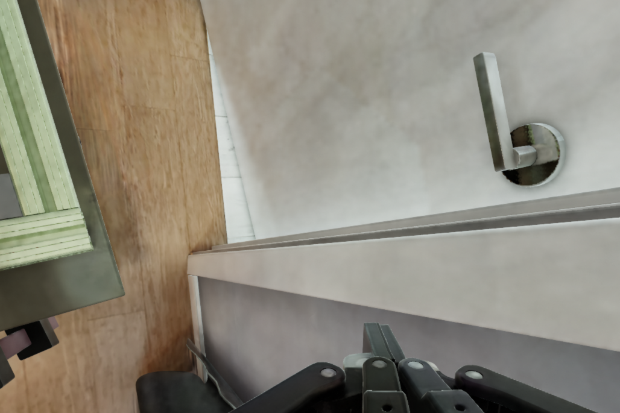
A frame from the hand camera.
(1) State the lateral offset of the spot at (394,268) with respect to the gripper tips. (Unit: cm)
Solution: 3cm right.
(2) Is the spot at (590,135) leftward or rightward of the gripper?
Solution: Right.
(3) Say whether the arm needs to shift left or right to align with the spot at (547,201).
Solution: Right.
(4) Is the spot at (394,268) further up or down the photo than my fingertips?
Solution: Up.
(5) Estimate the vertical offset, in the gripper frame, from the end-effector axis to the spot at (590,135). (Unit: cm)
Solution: 12cm up.
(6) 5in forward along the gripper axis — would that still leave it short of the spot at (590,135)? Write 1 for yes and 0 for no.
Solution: 1
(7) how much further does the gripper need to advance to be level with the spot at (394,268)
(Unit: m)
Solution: About 0.11m.
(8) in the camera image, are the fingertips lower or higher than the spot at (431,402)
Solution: Higher.
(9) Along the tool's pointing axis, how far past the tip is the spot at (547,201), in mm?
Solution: About 83mm.
